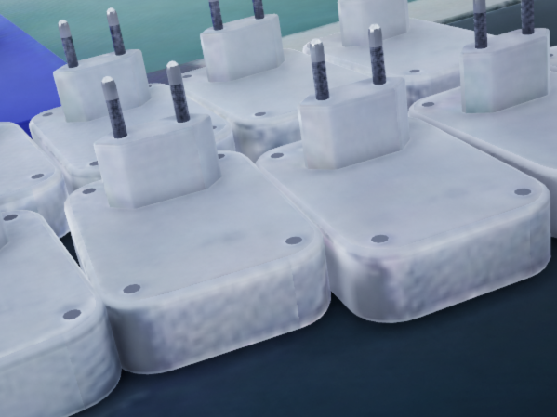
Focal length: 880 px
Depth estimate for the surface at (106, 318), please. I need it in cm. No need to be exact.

21 centimeters.

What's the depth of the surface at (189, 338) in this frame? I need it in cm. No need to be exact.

21 centimeters.

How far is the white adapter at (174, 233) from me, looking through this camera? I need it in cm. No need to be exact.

23 centimeters.

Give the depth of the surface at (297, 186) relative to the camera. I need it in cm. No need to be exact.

25 centimeters.

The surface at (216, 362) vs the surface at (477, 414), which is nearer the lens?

The surface at (477, 414).

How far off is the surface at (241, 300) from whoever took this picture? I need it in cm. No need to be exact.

21 centimeters.

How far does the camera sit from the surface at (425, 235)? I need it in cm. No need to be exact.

21 centimeters.

